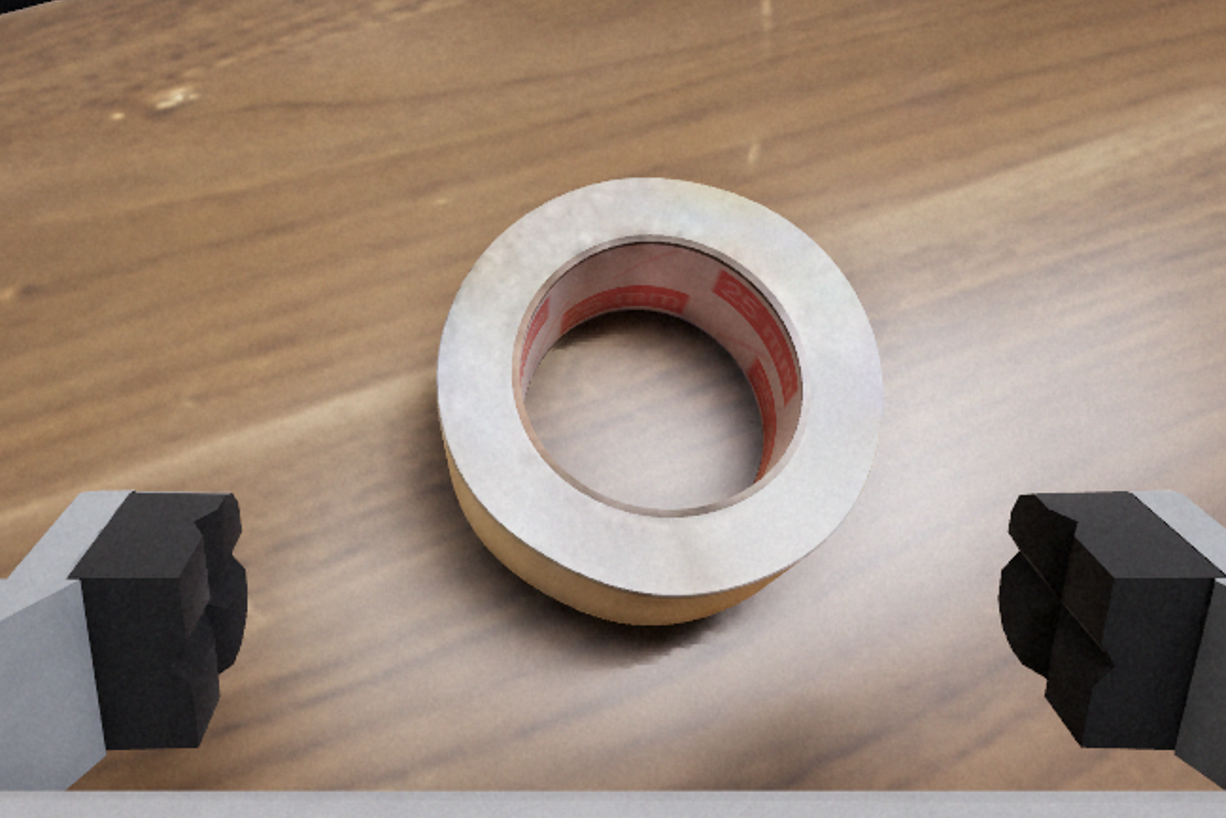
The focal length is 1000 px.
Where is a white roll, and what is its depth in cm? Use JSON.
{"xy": [826, 376], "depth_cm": 14.9}
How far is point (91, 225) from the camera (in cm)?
19.1
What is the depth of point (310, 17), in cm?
21.3
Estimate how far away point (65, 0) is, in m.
0.215
